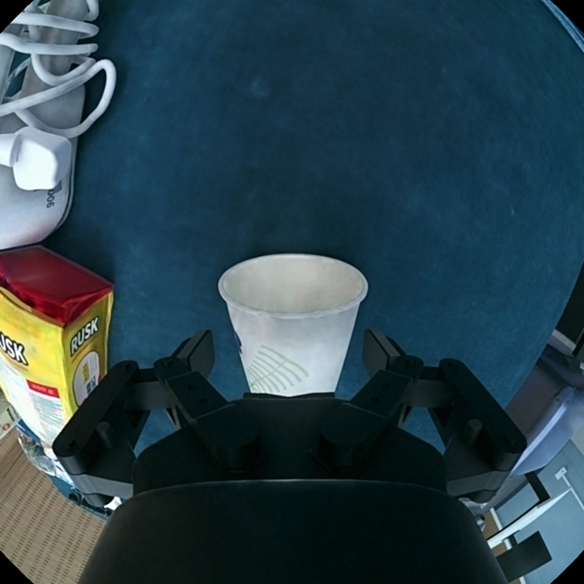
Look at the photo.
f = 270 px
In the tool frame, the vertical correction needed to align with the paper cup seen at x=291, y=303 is 15 mm up.
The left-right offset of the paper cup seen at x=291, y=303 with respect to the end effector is 2 mm right.
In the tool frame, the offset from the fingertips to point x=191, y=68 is 61 mm left, 172 mm up and 10 mm forward.
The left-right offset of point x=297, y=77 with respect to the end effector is 5 mm right.
